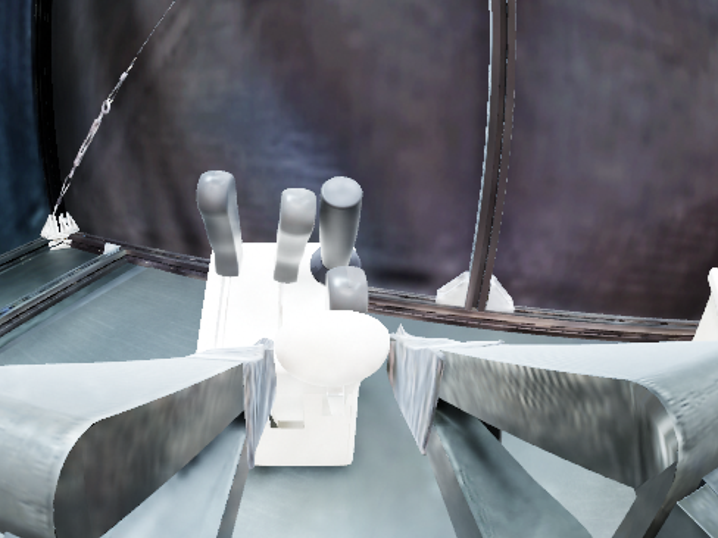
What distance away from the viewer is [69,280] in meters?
0.360

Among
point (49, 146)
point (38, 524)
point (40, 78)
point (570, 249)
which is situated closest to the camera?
point (38, 524)

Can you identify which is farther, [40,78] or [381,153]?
[40,78]

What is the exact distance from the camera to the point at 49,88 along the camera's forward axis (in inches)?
15.25

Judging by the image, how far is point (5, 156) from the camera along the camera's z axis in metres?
0.368

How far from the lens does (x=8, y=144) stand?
369mm

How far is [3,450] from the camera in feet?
0.054

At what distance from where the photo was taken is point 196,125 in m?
0.375

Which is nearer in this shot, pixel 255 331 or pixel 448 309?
pixel 255 331

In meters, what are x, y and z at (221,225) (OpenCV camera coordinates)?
(-0.052, -0.016, 0.143)

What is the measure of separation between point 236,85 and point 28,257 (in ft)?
1.331

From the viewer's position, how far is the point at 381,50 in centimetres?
30.4

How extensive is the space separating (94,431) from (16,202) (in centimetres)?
61.9

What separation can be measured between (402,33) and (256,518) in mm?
370

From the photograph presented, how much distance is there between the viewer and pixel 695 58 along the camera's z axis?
229mm

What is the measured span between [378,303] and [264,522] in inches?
9.32

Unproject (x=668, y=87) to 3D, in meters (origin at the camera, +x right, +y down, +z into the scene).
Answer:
(0.286, -0.148, 0.250)
